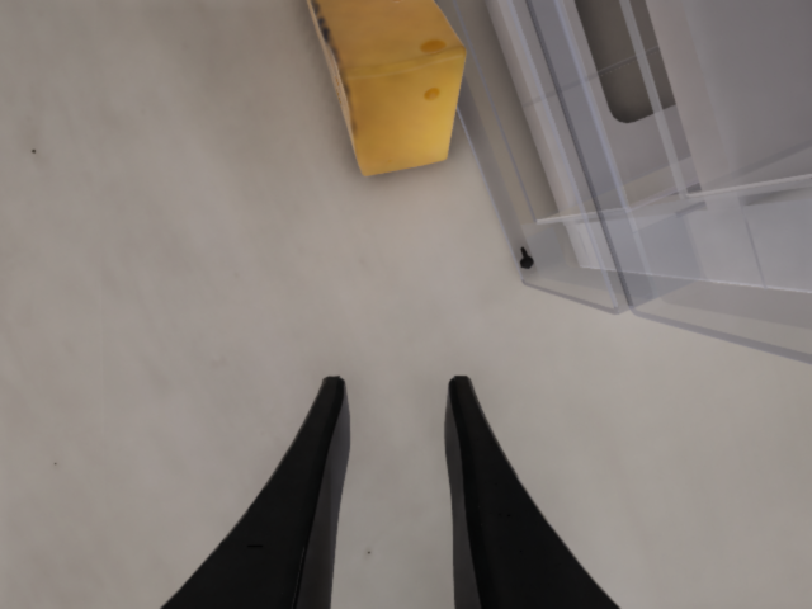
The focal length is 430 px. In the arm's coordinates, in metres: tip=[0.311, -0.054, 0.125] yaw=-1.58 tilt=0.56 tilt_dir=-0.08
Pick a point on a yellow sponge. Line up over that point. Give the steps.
Yellow sponge: pixel (418, 71)
Going straight down, the gripper lands at: (393, 358)
Gap right in the picture: about 0.005 m
Gap up in the picture: about 0.088 m
Picture right, in the arm's axes = (cos(yaw), sin(yaw)) = (cos(-1.58), sin(-1.58)) = (-0.009, -1.000)
Picture up, in the arm's axes = (-sin(yaw), cos(yaw)) = (1.000, -0.009)
Move = gap right * picture right + gap up * picture up = 0.005 * (-0.009, -1.000) + 0.088 * (1.000, -0.009) = (0.088, -0.006) m
New position = tip + move = (0.311, -0.054) + (0.088, -0.006) = (0.399, -0.060) m
Distance to move = sqrt(0.088^2 + (-0.006)^2) = 0.088 m
Lined up to begin with (within 0.02 m)? 0.088 >= 0.02, so no
